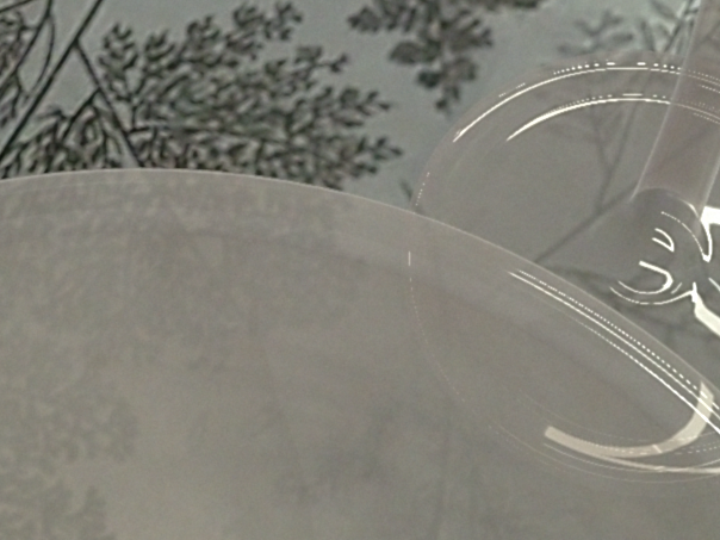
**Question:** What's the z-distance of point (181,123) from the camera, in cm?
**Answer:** Estimated at 27.2 cm.

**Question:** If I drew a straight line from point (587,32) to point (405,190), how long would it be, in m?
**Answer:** I get 0.039 m.

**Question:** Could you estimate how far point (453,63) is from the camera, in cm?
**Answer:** 27.7 cm.

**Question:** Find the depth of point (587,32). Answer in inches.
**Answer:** Roughly 11.0 in from the viewpoint.

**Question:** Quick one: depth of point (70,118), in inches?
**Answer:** Depth: 10.7 in.

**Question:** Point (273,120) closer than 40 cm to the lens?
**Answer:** Yes

